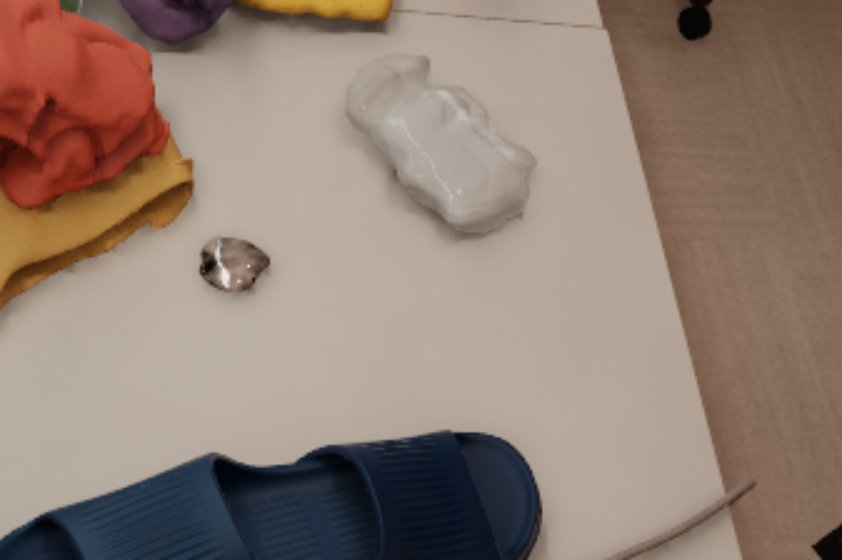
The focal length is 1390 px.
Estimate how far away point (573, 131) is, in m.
1.150
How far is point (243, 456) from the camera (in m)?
0.926
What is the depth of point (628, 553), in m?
0.918
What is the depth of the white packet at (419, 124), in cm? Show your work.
Real size ≈ 17.0 cm
Edge pixels: (360, 67), (513, 214)
Size in the image = √((513 - 360)² + (214 - 67)²) = 212 px
Distance = focal length · real size / size in the image = 1390 · 17.0 / 212 = 111.5 cm
